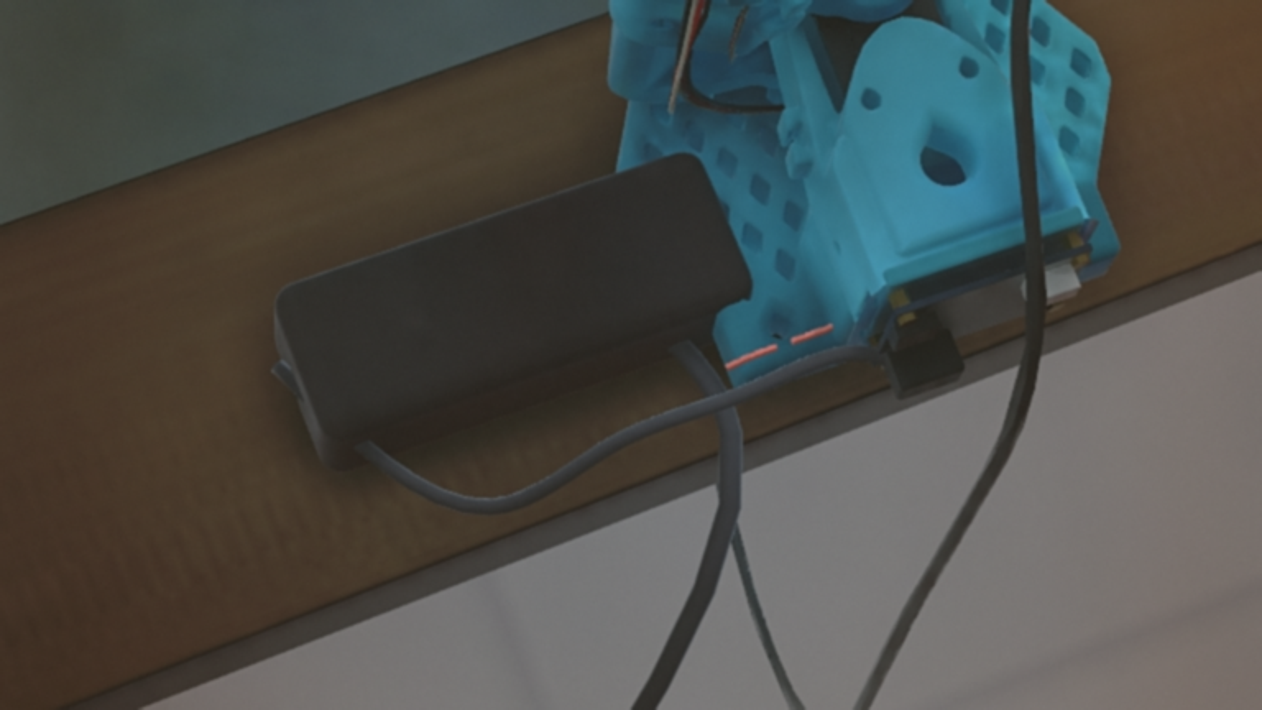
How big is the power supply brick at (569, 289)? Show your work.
Real size ≈ 9.6 cm
Edges: (297, 385), (732, 233)
Size in pixels = √((732 - 297)² + (385 - 233)²) = 461 px
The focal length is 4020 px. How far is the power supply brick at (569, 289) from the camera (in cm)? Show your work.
Depth = focal length × real size / size in pixels = 4020 × 9.6 / 461 = 83.7 cm
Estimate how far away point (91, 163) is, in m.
0.862
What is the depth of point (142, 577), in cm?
83.4
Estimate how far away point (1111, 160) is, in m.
0.883
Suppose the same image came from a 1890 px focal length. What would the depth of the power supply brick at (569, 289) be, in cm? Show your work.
Depth = focal length × real size / size in pixels = 1890 × 9.6 / 461 = 39.4 cm
